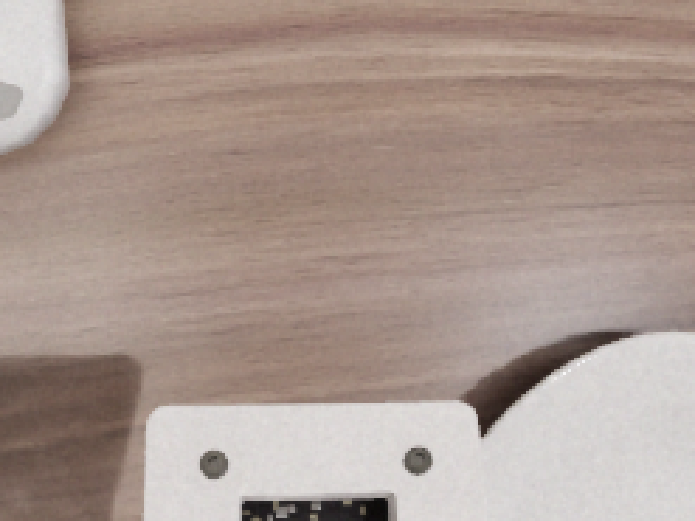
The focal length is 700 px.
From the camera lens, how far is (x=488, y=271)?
210mm

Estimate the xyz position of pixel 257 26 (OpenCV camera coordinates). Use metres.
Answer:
(-0.026, -0.073, 0.207)

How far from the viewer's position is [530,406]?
0.187 meters

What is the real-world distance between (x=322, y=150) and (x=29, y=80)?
0.287ft

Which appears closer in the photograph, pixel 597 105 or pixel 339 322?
pixel 339 322

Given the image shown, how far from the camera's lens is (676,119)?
0.751 ft

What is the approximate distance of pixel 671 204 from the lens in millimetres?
224

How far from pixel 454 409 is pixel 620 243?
148 mm

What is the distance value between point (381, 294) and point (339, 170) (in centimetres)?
3.8

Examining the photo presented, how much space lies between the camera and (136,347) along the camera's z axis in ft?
0.625

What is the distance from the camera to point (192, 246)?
196 mm

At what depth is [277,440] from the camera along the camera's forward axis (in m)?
0.090

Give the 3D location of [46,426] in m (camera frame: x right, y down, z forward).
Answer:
(-0.087, 0.047, 0.184)

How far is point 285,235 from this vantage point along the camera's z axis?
0.201 m

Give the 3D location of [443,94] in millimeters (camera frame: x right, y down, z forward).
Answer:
(31, -52, 214)

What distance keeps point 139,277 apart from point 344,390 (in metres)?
0.068

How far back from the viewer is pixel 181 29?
203mm

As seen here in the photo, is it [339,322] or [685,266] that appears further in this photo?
[685,266]

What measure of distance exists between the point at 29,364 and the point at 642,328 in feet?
0.634
